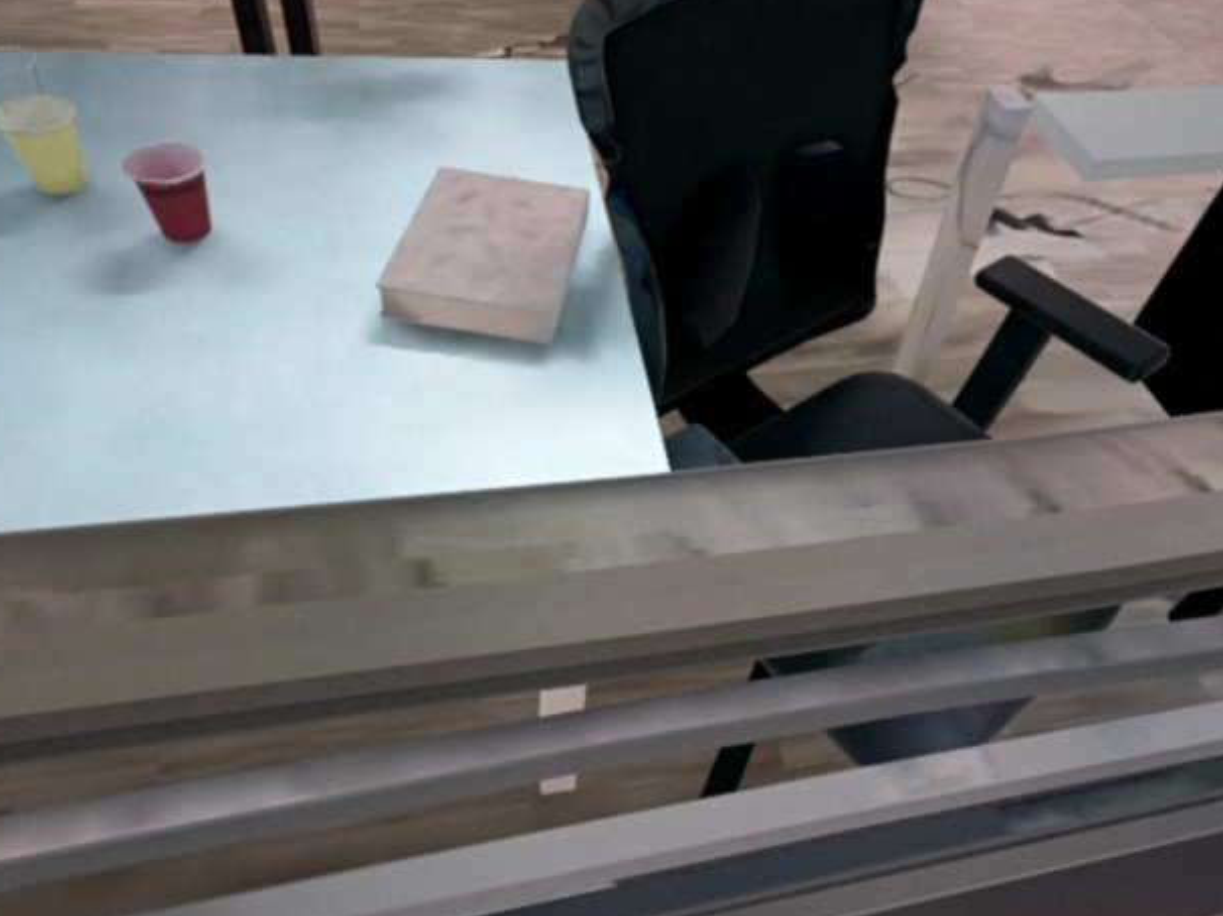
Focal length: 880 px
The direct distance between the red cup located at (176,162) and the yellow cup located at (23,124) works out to 0.182 metres.
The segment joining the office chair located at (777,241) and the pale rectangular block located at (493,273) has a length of 0.432 metres.
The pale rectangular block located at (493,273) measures 0.174 metres across.
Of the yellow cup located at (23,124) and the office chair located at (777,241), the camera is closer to the yellow cup.
